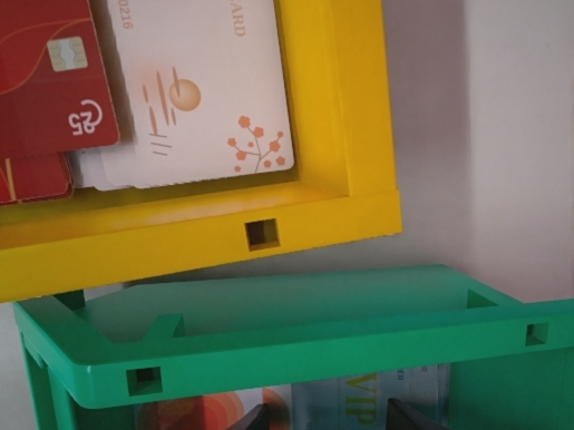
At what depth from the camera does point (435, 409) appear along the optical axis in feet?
0.475

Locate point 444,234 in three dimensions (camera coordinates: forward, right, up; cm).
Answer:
(16.0, 7.9, -1.0)

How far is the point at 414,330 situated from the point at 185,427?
12.3 centimetres

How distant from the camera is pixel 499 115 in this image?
6.09 inches

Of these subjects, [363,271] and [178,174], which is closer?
[178,174]

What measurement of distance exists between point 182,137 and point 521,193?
0.161 meters

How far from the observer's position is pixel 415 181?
155 millimetres

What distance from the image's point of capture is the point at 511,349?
0.081 m

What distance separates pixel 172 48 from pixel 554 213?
0.192 m

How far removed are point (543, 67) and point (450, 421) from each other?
0.584 ft

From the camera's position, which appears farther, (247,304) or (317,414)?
(317,414)

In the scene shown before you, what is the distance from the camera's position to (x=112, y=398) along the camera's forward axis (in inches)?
2.84

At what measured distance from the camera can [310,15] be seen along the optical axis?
0.082m

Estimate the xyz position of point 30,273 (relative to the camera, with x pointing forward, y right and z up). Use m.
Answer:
(0.067, -0.047, -0.011)

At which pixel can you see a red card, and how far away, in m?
(10,45), 0.117 m

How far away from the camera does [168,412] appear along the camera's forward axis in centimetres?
14.8

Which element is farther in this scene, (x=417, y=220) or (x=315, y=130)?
(x=417, y=220)

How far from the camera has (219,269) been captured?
0.152m
